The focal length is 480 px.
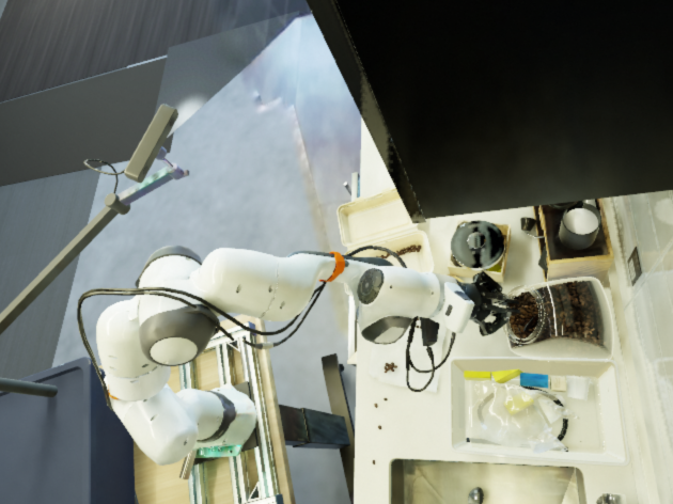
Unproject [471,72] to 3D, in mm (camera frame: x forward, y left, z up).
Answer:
(406, -113, 150)

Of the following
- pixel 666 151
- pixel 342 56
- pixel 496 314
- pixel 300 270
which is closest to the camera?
pixel 342 56

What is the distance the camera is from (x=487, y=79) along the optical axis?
1.355 ft

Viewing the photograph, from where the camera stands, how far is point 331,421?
1.789 m

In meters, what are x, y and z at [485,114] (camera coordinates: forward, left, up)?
(0.456, -0.140, 0.129)

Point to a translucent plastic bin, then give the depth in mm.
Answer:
(603,413), 1023 mm

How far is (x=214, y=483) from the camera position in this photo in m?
1.286

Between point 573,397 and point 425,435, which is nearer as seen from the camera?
point 573,397

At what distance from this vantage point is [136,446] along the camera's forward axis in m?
1.404

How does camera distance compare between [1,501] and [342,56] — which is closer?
[342,56]

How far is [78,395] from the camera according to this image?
1304 mm

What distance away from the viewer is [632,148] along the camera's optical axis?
498 millimetres

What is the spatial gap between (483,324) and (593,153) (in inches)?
19.96

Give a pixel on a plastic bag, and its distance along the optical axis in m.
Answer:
(491, 425), 1.060 m

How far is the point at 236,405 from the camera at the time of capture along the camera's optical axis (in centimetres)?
121.8

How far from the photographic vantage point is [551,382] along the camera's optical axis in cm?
104.9

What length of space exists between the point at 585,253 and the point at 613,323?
0.176 m

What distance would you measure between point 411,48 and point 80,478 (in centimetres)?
130.7

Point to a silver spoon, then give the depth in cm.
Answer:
(476, 501), 118.8 cm

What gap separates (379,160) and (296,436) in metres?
0.872
